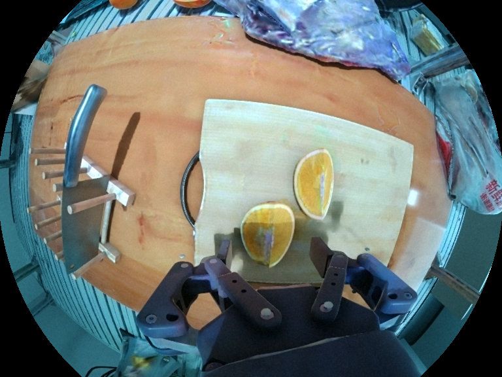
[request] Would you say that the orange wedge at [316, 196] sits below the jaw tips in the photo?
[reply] No.
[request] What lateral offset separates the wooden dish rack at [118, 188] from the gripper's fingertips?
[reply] Close to 21 cm to the left.
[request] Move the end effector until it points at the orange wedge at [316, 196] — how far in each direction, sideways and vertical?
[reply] Slide 5 cm to the right and 4 cm up.
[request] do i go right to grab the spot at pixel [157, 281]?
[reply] no
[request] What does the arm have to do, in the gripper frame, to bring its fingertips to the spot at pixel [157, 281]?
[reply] Using the gripper's own axes, the move from the fingertips to the spot at pixel [157, 281] is 18 cm to the left, 12 cm down and 7 cm forward.
